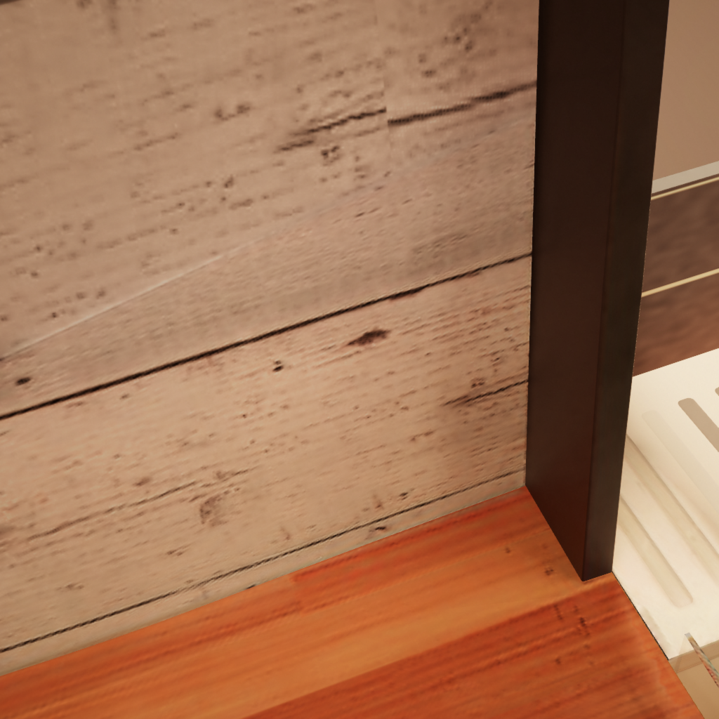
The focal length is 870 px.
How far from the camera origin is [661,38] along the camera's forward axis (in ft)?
0.625

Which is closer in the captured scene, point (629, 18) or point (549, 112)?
point (629, 18)

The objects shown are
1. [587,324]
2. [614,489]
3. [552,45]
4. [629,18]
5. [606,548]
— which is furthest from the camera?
[606,548]

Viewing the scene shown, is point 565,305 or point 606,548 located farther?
point 606,548

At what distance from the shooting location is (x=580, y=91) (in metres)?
0.213

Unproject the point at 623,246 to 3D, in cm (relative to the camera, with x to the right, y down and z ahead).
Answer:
(6.8, -2.9, 22.4)

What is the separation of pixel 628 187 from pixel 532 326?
8.4 cm

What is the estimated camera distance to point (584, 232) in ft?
0.763

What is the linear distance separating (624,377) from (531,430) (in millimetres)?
72

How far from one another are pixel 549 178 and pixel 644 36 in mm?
59

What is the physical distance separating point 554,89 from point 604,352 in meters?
0.074

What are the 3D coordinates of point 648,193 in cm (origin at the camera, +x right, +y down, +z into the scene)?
(7.2, -4.1, 21.6)

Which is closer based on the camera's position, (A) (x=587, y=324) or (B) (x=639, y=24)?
(B) (x=639, y=24)

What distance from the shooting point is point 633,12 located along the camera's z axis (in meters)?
0.185

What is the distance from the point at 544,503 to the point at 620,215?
14.8 centimetres

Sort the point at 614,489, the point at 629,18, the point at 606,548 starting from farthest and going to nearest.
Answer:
1. the point at 606,548
2. the point at 614,489
3. the point at 629,18

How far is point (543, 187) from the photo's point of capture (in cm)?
25.0

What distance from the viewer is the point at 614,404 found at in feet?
0.857

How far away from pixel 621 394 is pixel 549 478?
6.9 centimetres

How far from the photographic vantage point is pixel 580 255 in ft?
0.785

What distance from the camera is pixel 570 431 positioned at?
28.5cm

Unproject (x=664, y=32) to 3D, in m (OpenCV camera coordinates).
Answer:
(0.067, -0.072, 0.190)

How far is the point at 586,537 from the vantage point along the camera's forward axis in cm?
30.1
